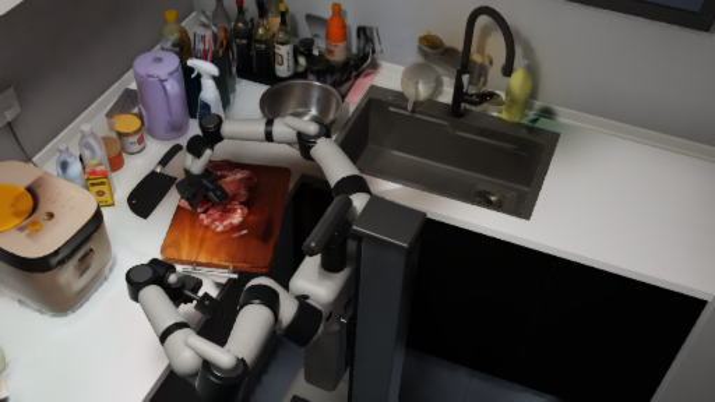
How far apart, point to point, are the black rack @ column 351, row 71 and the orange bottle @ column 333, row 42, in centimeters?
12 centimeters.

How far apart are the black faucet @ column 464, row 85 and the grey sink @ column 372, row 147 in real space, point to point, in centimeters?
45 centimeters.

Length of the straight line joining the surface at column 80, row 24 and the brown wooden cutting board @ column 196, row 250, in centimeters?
80 centimeters.

